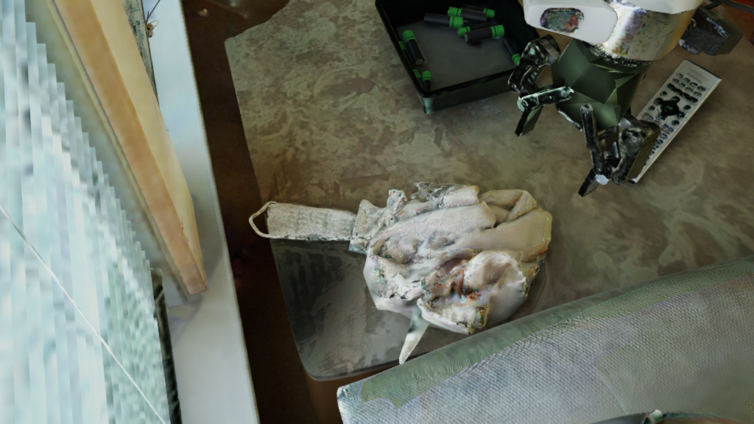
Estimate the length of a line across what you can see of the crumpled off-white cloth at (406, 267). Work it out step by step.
Physical size ~ 16.5 cm
Edge pixels: (396, 189), (416, 345)
Apparent size = sqrt((416 - 396)**2 + (345 - 189)**2) = 157 px
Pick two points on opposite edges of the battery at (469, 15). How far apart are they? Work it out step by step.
Physical size ~ 5.0 cm
Edge pixels: (447, 12), (485, 18)
Apparent size = sqrt((485 - 447)**2 + (18 - 12)**2) = 38 px
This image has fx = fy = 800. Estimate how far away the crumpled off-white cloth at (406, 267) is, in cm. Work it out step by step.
Distance from the camera = focal length * physical size / apparent size = 800 * 16.5 / 157 = 84.1 cm
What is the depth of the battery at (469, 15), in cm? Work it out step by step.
Distance from the camera = focal length * physical size / apparent size = 800 * 5.0 / 38 = 105.3 cm
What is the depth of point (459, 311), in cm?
77.9
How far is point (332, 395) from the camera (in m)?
0.881
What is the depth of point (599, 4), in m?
0.600
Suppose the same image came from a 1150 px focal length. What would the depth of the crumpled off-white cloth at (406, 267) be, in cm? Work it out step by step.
Distance from the camera = focal length * physical size / apparent size = 1150 * 16.5 / 157 = 120.9 cm
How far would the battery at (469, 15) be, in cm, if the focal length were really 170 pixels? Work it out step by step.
Distance from the camera = focal length * physical size / apparent size = 170 * 5.0 / 38 = 22.4 cm
